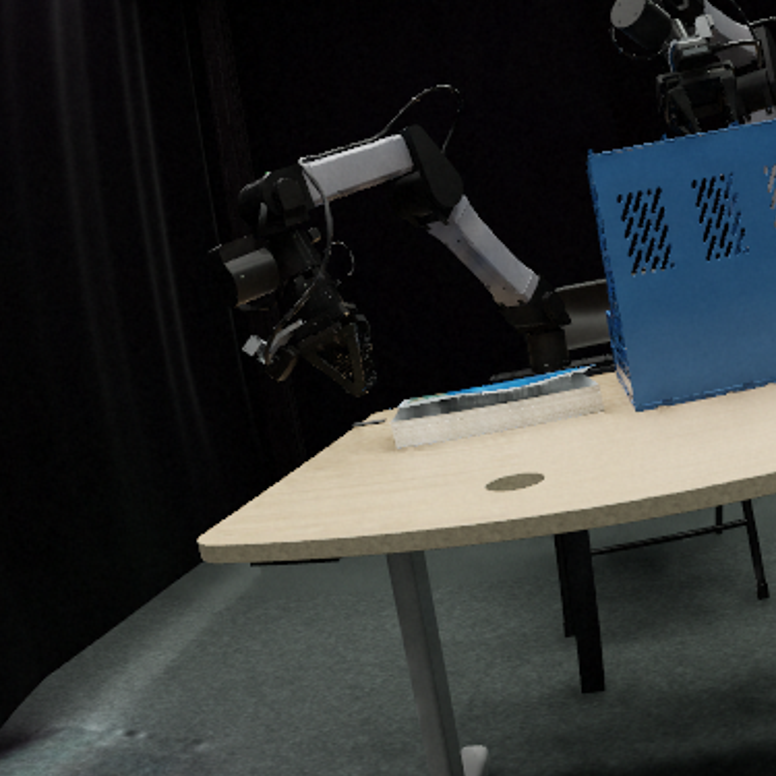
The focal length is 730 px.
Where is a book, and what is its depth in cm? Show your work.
Position in the image: (450, 425)
Edges: (391, 427), (599, 388)
Size in pixels = √((599 - 391)² + (427 - 388)²) = 212 px
Physical size ≈ 23.4 cm
Depth = focal length × physical size / size in pixels = 730 × 23.4 / 212 = 80.6 cm
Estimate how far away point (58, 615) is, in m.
1.29
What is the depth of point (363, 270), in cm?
236.9
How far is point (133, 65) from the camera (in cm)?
210.3
